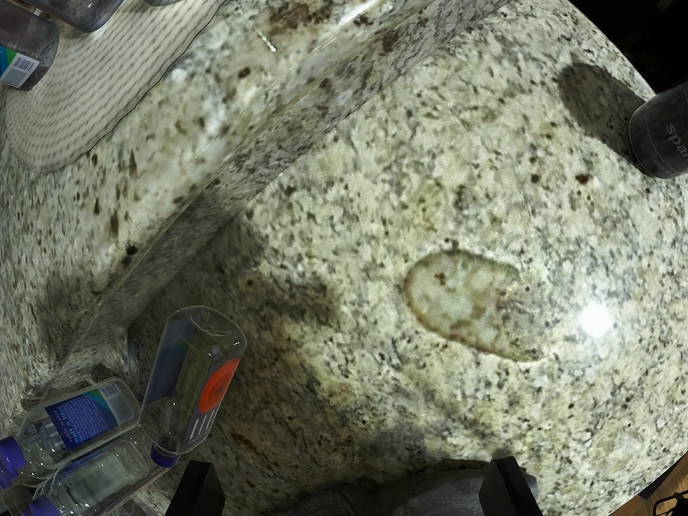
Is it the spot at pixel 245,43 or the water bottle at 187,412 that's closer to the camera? the spot at pixel 245,43
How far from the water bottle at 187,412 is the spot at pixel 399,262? approximately 8.2 inches
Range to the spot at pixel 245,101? approximately 6.4 inches
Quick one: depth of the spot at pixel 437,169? approximately 9.8 inches
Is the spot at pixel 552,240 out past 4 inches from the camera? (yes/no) yes
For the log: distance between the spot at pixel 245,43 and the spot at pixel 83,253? approximately 6.8 inches
